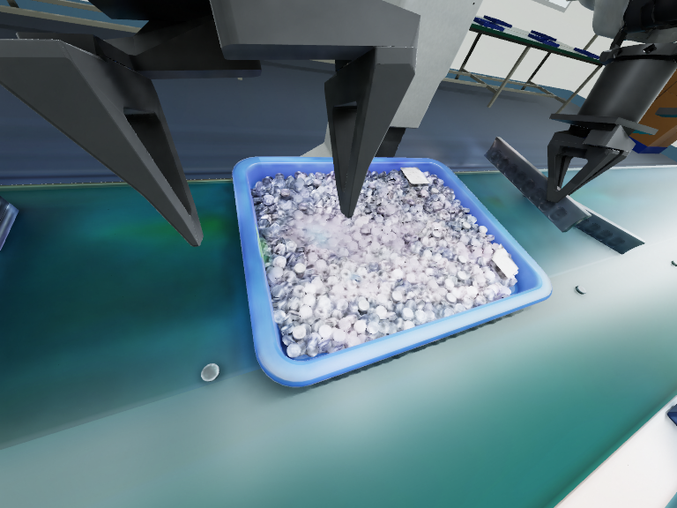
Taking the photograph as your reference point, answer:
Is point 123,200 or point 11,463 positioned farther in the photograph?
point 123,200

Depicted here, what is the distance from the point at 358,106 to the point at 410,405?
222 mm

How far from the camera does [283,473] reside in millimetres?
156

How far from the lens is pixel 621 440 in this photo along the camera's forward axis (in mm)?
217

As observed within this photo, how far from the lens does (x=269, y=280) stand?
8.56 inches

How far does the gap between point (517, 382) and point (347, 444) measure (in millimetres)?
181

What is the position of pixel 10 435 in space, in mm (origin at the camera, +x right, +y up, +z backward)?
(-199, -110, -140)

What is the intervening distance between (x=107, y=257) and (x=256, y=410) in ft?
0.641

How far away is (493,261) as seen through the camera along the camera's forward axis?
0.974ft

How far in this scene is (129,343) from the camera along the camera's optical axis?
7.05 inches

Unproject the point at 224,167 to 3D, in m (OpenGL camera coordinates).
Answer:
(-0.737, 0.560, -1.486)

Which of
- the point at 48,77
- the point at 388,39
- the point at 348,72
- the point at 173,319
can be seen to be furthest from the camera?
the point at 173,319

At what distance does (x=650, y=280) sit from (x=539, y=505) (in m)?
0.444

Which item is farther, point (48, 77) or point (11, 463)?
point (11, 463)

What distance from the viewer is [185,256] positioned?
0.231 meters

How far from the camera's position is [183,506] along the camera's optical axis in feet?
0.453

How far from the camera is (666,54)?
0.746 feet
